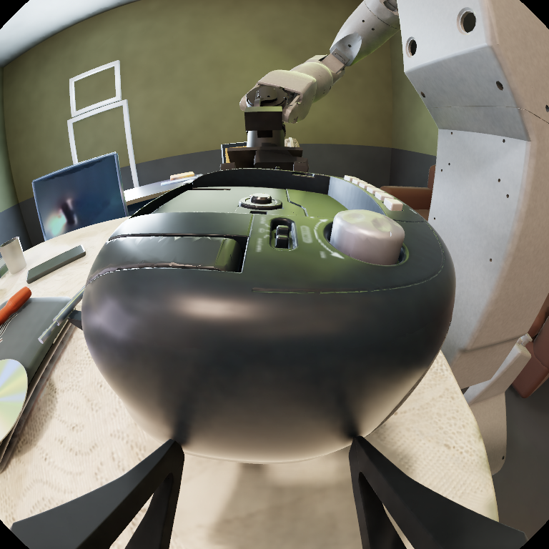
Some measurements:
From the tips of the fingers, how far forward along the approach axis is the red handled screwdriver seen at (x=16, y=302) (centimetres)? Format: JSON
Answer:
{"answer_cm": 14.3}
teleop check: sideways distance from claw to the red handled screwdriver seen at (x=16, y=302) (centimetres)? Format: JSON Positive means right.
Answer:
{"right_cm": -36.2}
